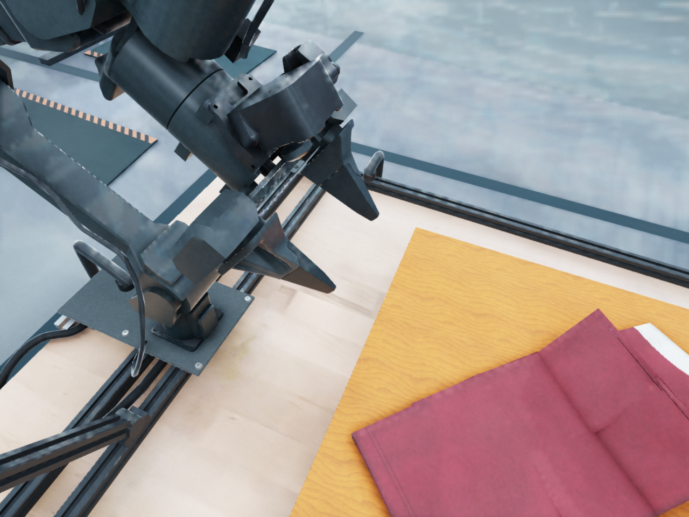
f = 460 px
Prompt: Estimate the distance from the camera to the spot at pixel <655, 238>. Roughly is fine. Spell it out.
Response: one hundred eighty-six centimetres

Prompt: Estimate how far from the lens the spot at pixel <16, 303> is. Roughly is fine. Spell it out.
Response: one hundred fifty-one centimetres

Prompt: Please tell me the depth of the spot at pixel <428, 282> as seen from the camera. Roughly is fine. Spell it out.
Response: fifty-seven centimetres

